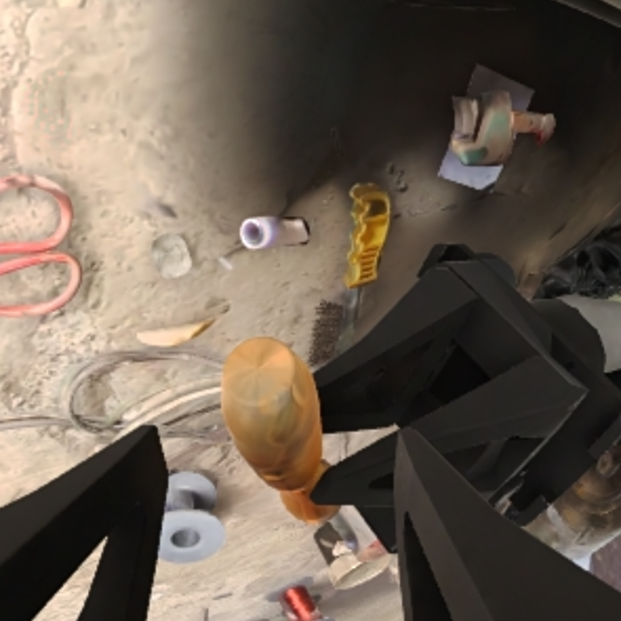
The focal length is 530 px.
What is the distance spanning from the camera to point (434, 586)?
2.97 inches

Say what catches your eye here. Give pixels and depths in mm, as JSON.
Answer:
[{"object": "copper wire spool", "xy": [299, 605], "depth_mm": 921}, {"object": "orange screwdriver", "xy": [251, 409], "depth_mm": 99}]

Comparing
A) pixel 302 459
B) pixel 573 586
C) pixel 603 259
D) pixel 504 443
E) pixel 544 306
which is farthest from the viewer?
pixel 603 259

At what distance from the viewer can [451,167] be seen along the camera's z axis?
1.373ft

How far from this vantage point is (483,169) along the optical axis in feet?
1.429

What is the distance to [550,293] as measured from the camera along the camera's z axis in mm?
620

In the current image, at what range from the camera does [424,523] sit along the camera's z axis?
6.7 cm

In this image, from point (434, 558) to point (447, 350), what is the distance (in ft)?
0.438

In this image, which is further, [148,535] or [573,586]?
[148,535]

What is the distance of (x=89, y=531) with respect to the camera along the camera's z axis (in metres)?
0.064

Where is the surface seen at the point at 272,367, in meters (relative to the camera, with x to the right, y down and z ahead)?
(-0.007, 0.011, 0.103)

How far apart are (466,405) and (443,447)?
0.013 metres

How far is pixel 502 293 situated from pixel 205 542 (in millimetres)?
454

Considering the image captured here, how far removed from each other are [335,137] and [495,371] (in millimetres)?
242

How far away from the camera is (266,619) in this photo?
107.8 centimetres

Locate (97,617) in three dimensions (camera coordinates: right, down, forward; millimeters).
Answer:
(-35, 50, 72)

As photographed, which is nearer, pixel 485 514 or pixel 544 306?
pixel 485 514

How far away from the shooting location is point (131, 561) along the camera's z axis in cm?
7.9
